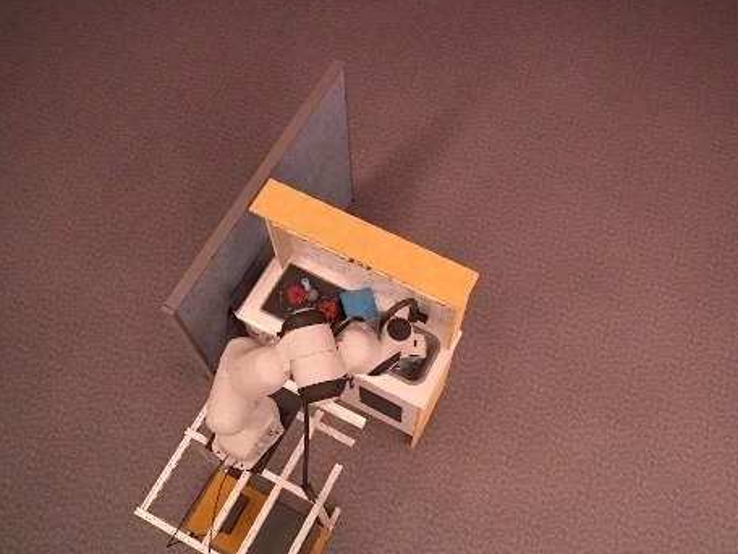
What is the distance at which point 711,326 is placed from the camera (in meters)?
2.990

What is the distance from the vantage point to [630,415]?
2840 millimetres

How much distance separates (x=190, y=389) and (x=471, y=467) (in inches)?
44.79

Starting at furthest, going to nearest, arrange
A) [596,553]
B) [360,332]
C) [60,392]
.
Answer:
[60,392] → [596,553] → [360,332]

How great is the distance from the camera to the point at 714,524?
266.7 centimetres

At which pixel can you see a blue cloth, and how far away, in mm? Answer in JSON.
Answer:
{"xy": [355, 298], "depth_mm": 2354}

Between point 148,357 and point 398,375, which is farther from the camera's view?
point 148,357

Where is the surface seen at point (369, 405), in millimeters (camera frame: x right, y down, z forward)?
(3, 445, 2534)

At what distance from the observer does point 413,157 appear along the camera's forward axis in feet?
11.005

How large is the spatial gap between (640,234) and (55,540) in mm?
2629

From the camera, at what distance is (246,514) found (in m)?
2.624

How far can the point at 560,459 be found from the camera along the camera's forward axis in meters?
2.774

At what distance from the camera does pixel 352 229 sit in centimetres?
198.4

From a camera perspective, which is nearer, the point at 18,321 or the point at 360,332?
the point at 360,332

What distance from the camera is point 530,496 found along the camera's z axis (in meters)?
2.719

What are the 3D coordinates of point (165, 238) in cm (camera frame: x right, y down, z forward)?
(-87.8, -16.5, 319.4)

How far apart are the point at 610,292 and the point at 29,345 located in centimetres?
239.8

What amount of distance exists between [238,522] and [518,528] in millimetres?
1013
